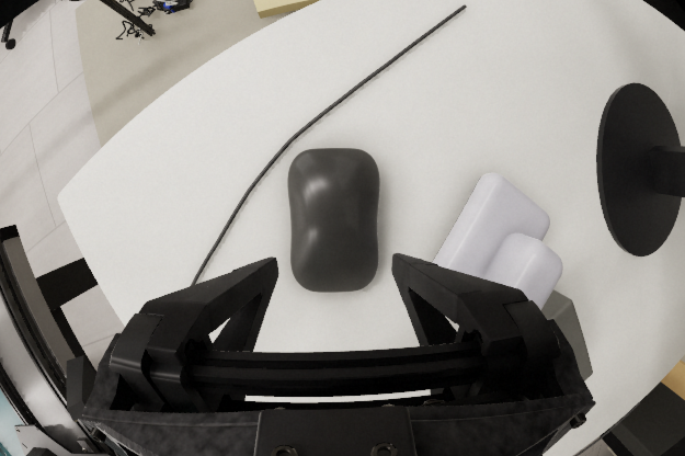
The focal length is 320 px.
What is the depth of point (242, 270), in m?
0.136
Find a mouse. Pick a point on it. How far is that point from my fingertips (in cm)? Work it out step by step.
Where the fingertips would meet: pixel (332, 262), depth ≈ 16.3 cm
Mouse: pixel (346, 196), depth ≈ 19.4 cm
Forward = object depth − fingertip depth = 19.4 − 16.3 = 3.1 cm
Right of the fingertips ≈ 0.8 cm
Down from the fingertips ≈ -3.9 cm
Distance = √(forward² + right² + down²) = √(3.1² + 0.8² + (-3.9)²) = 5.0 cm
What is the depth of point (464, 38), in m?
0.203
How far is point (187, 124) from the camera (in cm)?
21.3
